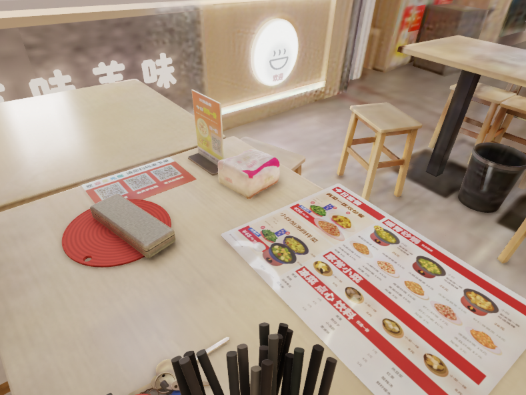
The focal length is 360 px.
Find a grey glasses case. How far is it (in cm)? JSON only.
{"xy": [120, 217], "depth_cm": 61.2}
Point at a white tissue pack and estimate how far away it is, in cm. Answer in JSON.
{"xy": [259, 171], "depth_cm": 71.6}
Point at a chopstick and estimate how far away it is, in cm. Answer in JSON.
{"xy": [232, 383], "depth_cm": 22.6}
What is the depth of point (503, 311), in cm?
52.0
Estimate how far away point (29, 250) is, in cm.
58.2
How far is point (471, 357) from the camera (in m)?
0.462
